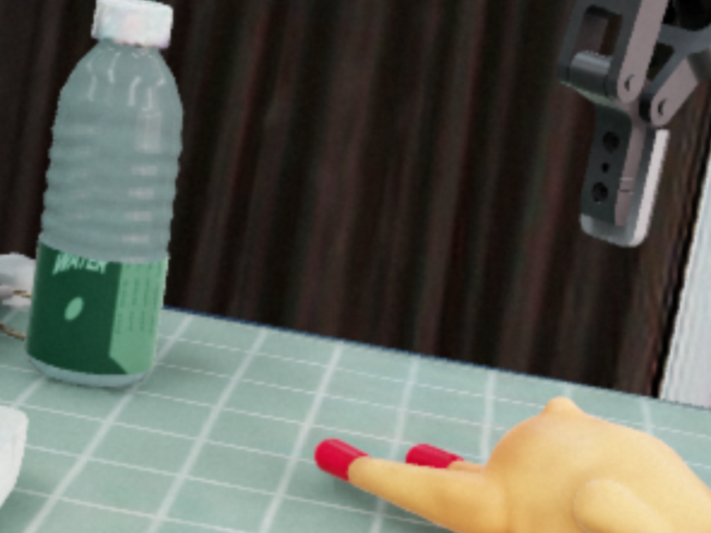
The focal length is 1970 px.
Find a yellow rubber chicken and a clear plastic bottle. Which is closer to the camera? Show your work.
Yellow rubber chicken: at (666, 522), depth ~ 66.2 cm
Clear plastic bottle: at (102, 318), depth ~ 84.1 cm
Comparison: 66.2 < 84.1
Closer to the camera: yellow rubber chicken
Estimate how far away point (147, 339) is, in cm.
85.8
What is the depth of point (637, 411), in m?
0.96
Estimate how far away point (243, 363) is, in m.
0.93
